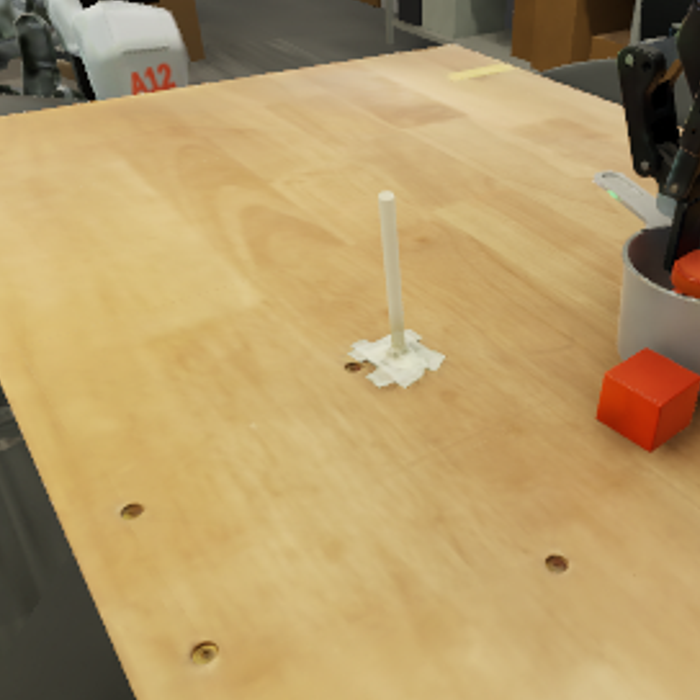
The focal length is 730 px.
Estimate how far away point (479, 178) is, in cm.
58.3
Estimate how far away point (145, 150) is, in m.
0.61
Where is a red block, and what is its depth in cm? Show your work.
Location: (629, 407)
Edge pixels: (626, 436), (668, 359)
Apparent span = sqrt((668 - 626)^2 + (436 - 359)^2) = 88 px
Real span ≈ 4.2 cm
Distance = focal length * real span / apparent span = 730 * 4.2 / 88 = 34.8 cm
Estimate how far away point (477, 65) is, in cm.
83.3
